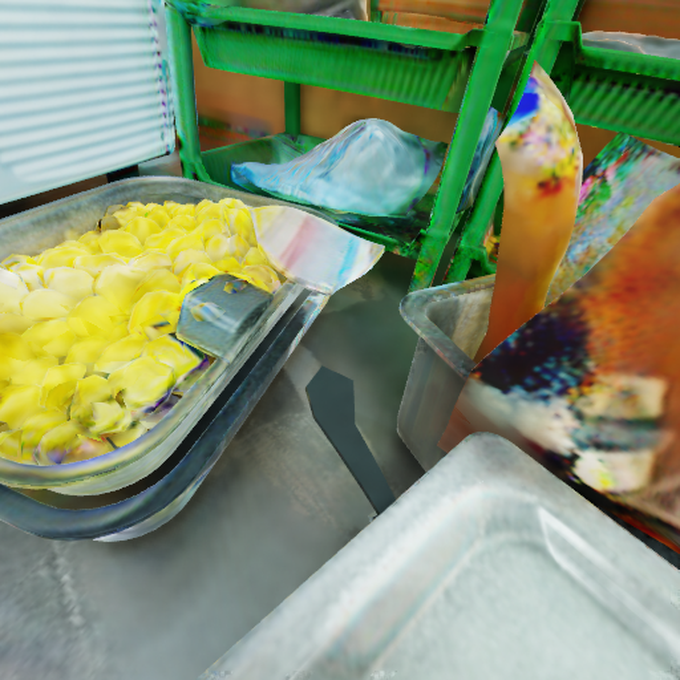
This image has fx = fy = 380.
Between pixel <652, 372> and the pale blue bag at <376, 161>, which is nearer the lens?
Answer: pixel <652, 372>
Between the striped packet at <310, 262> and the scoop at <209, 334>, which is nearer the lens?
Answer: the scoop
Between pixel <264, 368> and the dark grey utensil at <331, 413>, which is nearer the lens?
Answer: the dark grey utensil at <331, 413>
Between pixel <538, 469> and pixel <465, 121>, which is nearer the lens?
Answer: pixel <538, 469>
